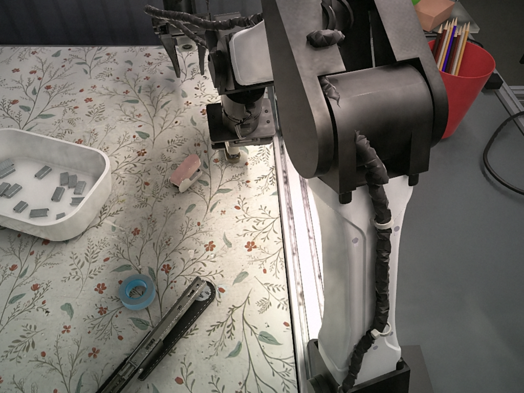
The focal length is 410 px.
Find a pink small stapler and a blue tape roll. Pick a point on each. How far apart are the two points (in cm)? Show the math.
Pink small stapler: at (182, 178), depth ~ 69.2 cm
Blue tape roll: at (135, 304), depth ~ 56.1 cm
Difference in the image plane ~ 18.3 cm
Depth difference = 69.2 - 56.1 = 13.1 cm
Total distance = sqrt(difference in the image plane**2 + depth difference**2) = sqrt(18.3**2 + 13.1**2) = 22.5 cm
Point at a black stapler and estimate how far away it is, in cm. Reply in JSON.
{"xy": [135, 363], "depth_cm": 50.4}
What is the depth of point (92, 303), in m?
0.58
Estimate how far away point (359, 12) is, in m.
0.29
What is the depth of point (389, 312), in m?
0.33
